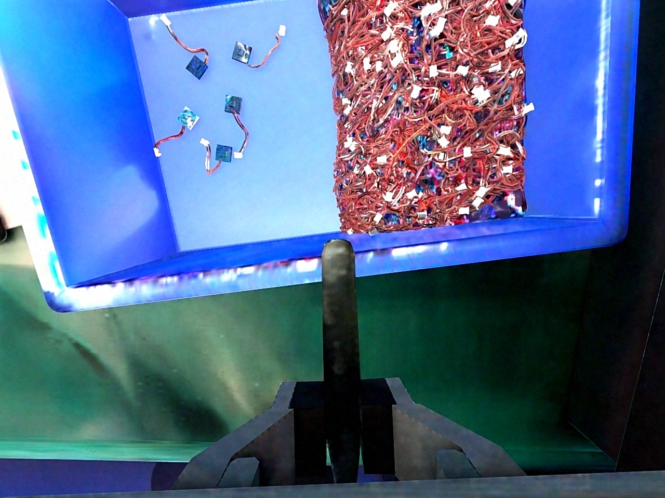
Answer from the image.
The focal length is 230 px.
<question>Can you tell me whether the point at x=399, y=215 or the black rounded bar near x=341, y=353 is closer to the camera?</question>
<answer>The black rounded bar near x=341, y=353.</answer>
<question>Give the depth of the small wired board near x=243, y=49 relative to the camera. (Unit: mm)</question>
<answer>145 millimetres.</answer>
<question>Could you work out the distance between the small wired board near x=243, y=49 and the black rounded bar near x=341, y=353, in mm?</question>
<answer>183 millimetres.</answer>
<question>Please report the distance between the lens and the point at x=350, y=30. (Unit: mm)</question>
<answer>131 millimetres.</answer>
